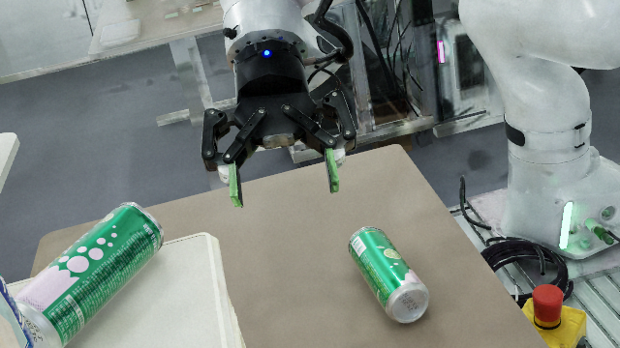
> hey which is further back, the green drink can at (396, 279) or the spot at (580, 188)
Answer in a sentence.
As for the green drink can at (396, 279) and the spot at (580, 188), the farther away is the spot at (580, 188).
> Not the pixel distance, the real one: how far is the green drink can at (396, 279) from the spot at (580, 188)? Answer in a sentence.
Measured point to point, the green drink can at (396, 279) and the spot at (580, 188) are 14.0 in apart.
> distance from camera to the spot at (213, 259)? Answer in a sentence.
From where the picture was taken, the spot at (213, 259) is about 22.6 in away.
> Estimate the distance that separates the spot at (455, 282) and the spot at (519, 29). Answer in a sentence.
As the crow flies, the spot at (455, 282) to the spot at (519, 29) is 12.8 in.
